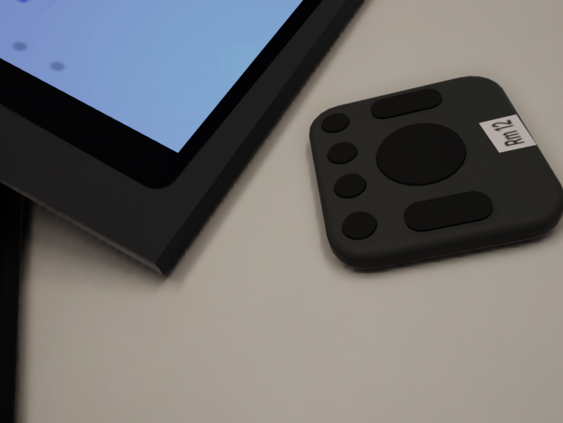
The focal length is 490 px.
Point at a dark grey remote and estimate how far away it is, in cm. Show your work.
Pixel: (425, 143)
Edges: (318, 191), (539, 149)
Span in pixels = √((539 - 318)² + (191 - 149)²) = 225 px
Physical span ≈ 8.3 cm
Depth = focal length · physical span / span in pixels = 490 · 8.3 / 225 = 18.1 cm
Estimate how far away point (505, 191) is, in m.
0.171
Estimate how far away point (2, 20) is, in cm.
22.2
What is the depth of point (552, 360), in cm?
14.0
